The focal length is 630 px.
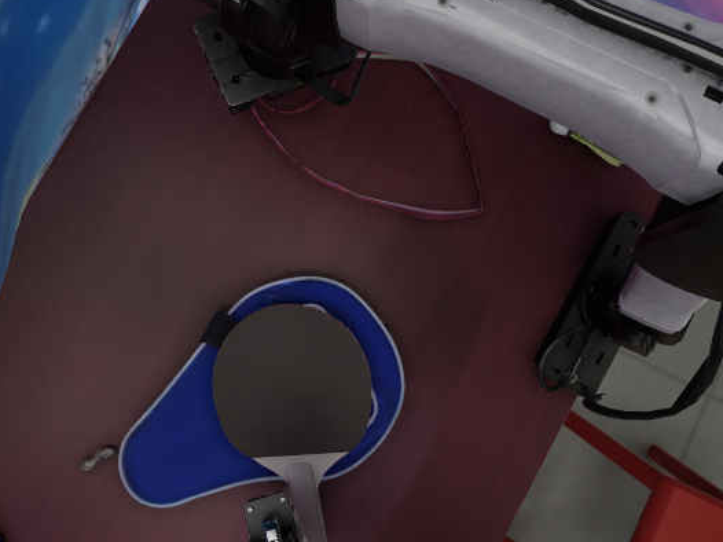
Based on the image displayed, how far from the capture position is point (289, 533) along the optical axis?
38.5 centimetres

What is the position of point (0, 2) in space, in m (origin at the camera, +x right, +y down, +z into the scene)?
(-0.245, -0.182, 0.419)

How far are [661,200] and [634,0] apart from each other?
0.379 ft

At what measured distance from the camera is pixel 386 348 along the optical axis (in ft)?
2.096

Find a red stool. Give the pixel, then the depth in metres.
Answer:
(682, 512), 1.036 metres

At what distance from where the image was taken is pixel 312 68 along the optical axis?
0.443m

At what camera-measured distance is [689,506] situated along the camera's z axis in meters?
1.038

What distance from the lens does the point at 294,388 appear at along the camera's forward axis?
1.956 ft

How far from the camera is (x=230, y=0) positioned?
269 millimetres

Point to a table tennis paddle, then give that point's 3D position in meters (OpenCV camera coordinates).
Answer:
(301, 414), at (-0.057, 0.137, 0.598)

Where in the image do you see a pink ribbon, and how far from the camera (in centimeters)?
(437, 216), 66.3 centimeters

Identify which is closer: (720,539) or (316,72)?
(316,72)

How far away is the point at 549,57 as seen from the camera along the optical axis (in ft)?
0.822

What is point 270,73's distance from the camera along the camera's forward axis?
42.3 cm

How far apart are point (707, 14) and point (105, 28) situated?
0.529 m

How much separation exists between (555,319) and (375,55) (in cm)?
34.5

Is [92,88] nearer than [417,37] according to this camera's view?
No

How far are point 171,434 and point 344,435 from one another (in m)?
0.168

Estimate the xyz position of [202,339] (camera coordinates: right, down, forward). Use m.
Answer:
(-0.155, 0.066, 0.607)

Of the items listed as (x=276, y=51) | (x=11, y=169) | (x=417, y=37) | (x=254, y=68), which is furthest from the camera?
(x=11, y=169)
